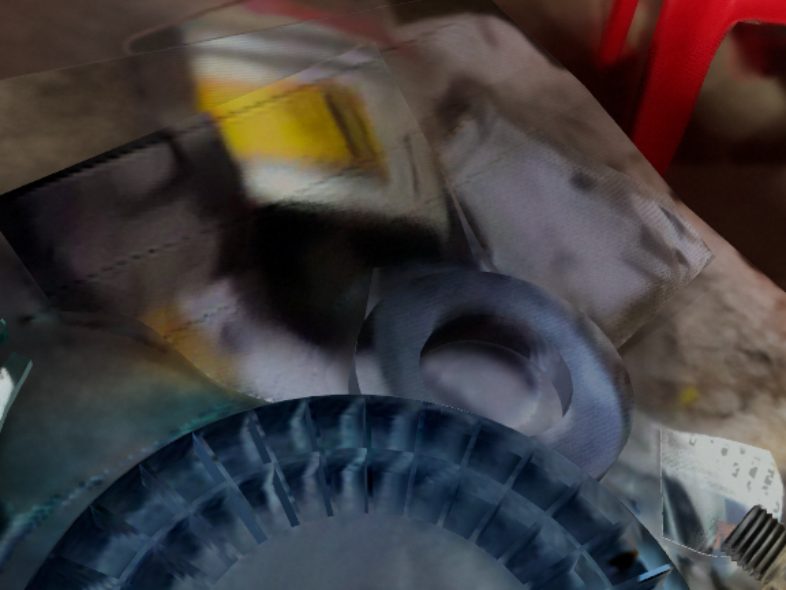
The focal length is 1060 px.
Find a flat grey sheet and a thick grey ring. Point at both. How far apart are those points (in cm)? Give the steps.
Flat grey sheet: pixel (605, 223), depth ≈ 41.5 cm
Thick grey ring: pixel (562, 333), depth ≈ 36.6 cm
Difference in the image plane ≈ 4.8 cm
Depth difference = 41.5 - 36.6 = 4.9 cm
Straight-line distance = √(difference in the image plane² + depth difference²) = √(4.8² + 4.9²) = 6.9 cm
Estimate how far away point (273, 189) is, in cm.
37.7
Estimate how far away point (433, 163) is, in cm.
43.8
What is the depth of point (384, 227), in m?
0.40
